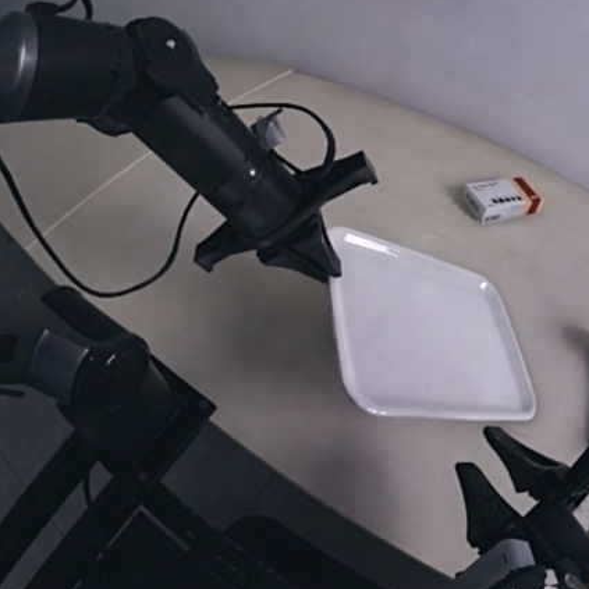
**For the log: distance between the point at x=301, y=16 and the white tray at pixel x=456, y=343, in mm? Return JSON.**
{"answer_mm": 768}

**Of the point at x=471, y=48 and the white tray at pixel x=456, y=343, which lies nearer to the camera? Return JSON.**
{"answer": "white tray at pixel x=456, y=343"}

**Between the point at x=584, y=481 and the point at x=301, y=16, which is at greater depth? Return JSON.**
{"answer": "point at x=301, y=16"}

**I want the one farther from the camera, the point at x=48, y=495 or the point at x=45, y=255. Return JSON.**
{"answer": "point at x=45, y=255"}

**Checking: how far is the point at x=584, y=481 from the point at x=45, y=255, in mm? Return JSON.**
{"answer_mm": 711}

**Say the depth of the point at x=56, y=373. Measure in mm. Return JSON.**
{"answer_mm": 226}

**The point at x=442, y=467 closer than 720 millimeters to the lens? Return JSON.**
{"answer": true}

